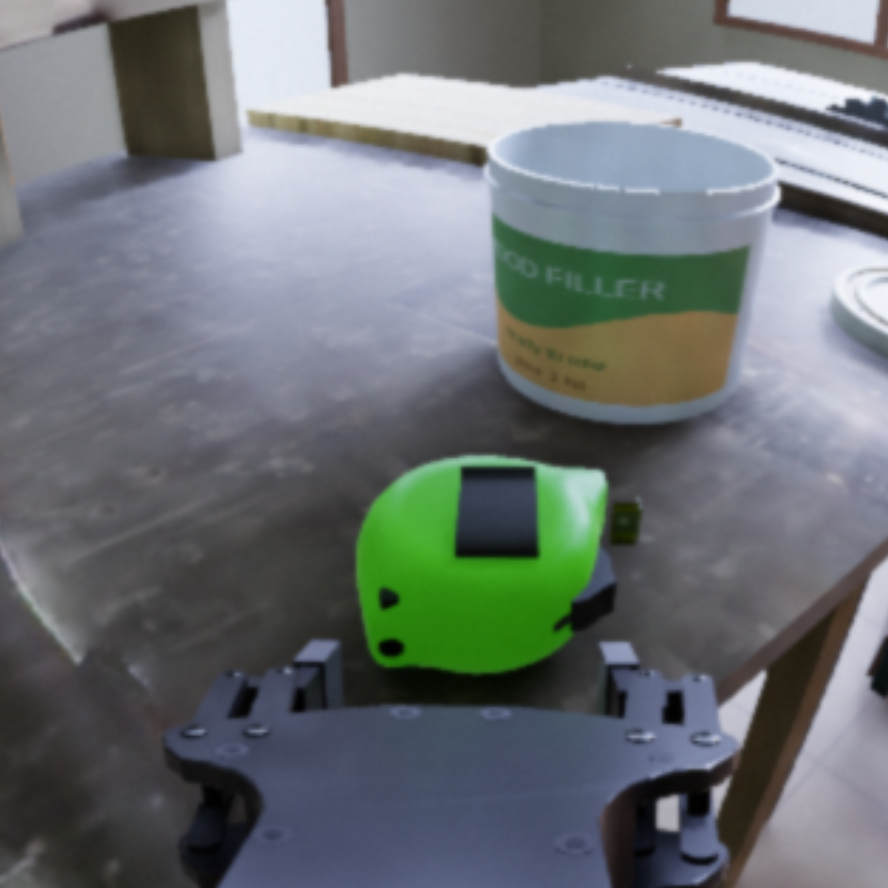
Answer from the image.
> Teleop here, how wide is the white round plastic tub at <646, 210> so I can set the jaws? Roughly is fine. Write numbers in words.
Ten centimetres
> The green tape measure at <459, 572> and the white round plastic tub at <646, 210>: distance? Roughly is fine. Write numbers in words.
Fourteen centimetres
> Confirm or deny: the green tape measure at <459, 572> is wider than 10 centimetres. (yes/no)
No
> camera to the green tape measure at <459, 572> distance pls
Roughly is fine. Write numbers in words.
Twenty centimetres
